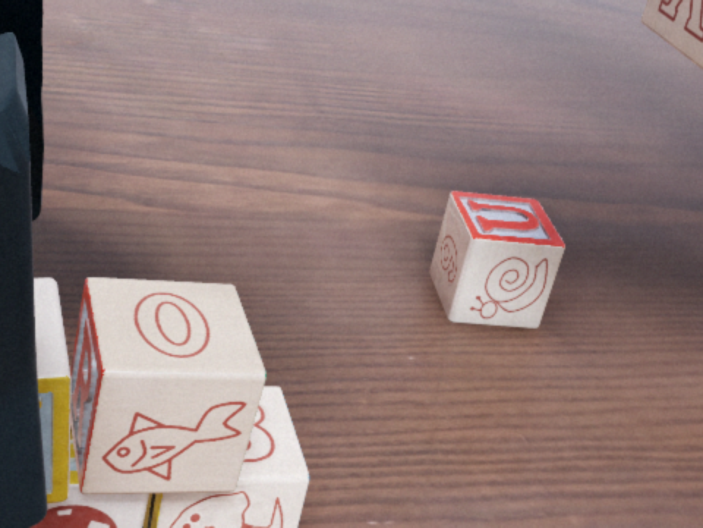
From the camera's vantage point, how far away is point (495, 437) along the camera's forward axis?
0.294 m

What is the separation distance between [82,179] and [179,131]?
0.056 m

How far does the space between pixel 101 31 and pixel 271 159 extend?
12.2 centimetres

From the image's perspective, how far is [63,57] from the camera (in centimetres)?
44.4

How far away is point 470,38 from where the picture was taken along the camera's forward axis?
56.5 centimetres

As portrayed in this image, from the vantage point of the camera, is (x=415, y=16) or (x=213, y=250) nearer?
(x=213, y=250)

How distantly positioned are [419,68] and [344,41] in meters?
0.039

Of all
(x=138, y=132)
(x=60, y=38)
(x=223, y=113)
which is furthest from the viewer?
(x=60, y=38)

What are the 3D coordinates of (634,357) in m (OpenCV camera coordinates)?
(0.086, 0.028, 0.342)

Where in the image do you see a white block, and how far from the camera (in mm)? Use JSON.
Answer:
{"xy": [142, 389], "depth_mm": 192}

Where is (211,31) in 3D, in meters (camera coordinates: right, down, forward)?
(-0.063, -0.105, 0.502)

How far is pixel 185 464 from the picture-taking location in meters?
0.205

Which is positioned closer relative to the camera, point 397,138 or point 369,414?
point 369,414

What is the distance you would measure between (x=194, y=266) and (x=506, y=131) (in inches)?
7.35

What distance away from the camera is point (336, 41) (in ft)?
1.714

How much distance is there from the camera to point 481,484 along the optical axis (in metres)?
0.277

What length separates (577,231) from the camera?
16.00 inches

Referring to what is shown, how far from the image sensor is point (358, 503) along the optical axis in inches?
10.32
